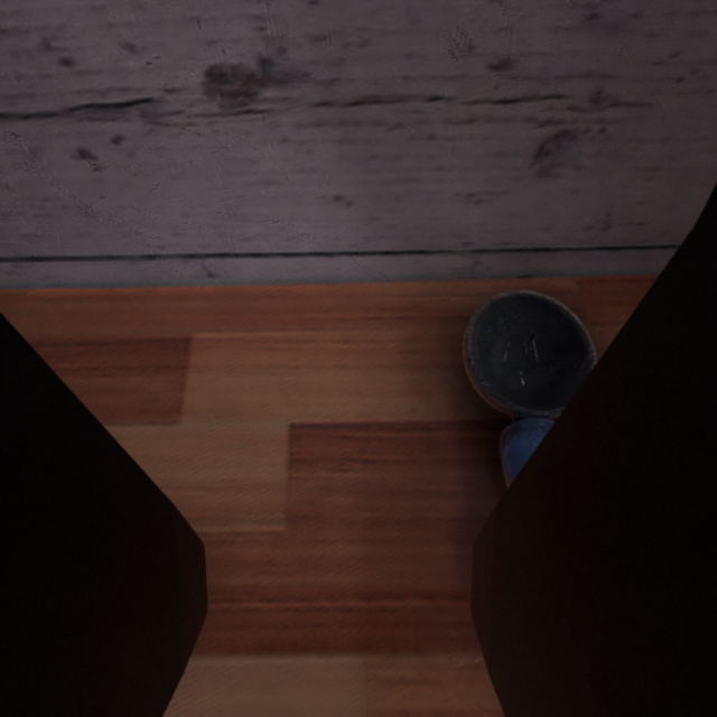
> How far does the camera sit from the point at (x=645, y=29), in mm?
About 135 millimetres.
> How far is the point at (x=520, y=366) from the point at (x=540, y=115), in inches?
About 3 inches.
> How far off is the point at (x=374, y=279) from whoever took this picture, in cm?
About 21 centimetres.
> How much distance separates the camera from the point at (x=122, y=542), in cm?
About 7 centimetres.
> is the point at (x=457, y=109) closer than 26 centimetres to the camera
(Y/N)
Y.
